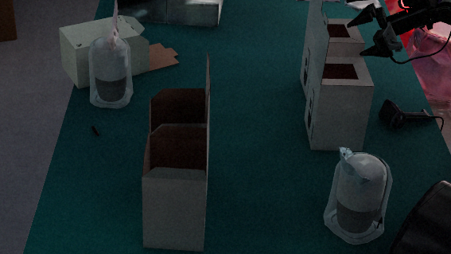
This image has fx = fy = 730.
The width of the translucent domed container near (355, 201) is 0.14 metres.
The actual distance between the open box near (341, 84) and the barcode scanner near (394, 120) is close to 0.30 metres.
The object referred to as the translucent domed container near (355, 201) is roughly 0.24 metres long.
